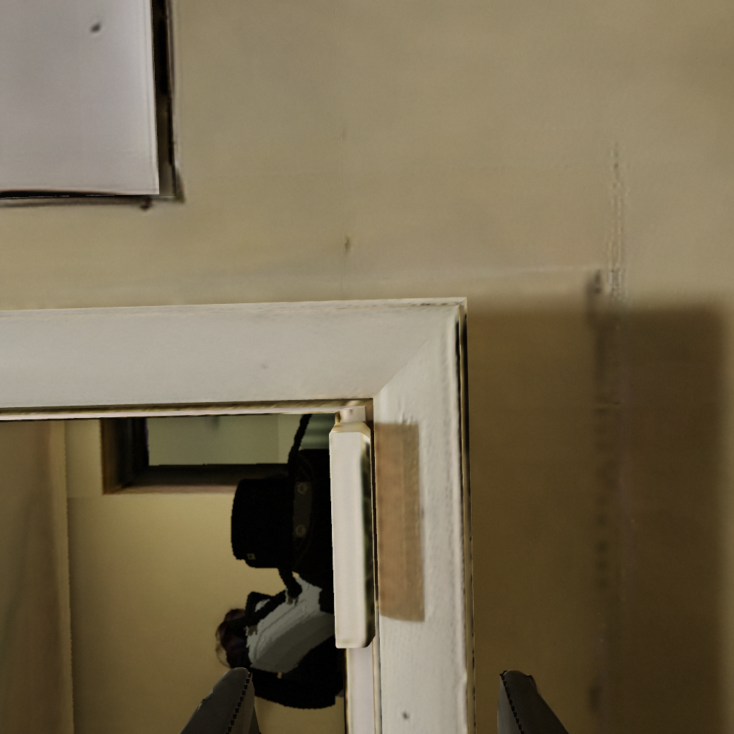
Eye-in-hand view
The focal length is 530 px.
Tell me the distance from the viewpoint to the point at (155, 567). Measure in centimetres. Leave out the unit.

15.3

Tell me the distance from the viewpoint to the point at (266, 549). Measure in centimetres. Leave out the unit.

15.2

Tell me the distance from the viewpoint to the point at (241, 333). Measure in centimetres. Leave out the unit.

14.1

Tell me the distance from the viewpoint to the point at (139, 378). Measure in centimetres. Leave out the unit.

14.3

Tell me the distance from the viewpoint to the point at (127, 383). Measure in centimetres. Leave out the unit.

14.3

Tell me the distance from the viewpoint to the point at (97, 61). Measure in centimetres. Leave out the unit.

24.6

